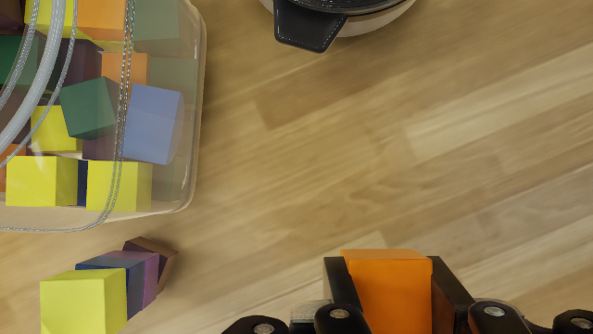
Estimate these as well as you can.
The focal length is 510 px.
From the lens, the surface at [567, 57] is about 0.309 meters away.
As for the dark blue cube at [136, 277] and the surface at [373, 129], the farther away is the surface at [373, 129].
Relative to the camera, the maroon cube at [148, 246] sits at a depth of 0.291 meters.
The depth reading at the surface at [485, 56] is 0.310 meters.
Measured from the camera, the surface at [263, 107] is 0.310 meters away.
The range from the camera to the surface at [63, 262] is 0.309 meters.
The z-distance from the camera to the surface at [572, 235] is 0.306 meters.
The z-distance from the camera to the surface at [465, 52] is 0.310 meters.
